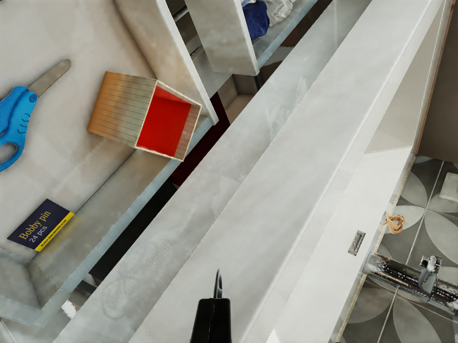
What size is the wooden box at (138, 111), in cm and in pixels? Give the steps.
Real size ≈ 11.2 cm
Opposite edges: (97, 97), (194, 130)
Size in pixels = sqrt((194 - 97)^2 + (130 - 97)^2) = 102 px
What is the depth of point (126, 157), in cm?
38.4
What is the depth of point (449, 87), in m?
0.621
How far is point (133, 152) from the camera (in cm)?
39.0
